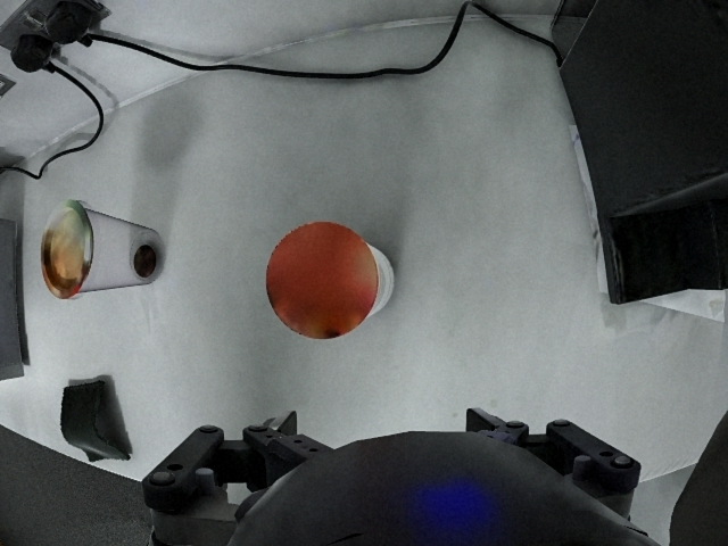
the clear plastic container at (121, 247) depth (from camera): 322 mm
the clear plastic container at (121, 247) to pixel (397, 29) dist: 395 mm
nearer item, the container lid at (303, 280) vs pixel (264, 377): The container lid at (303, 280)
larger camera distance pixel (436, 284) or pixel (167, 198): Pixel (167, 198)
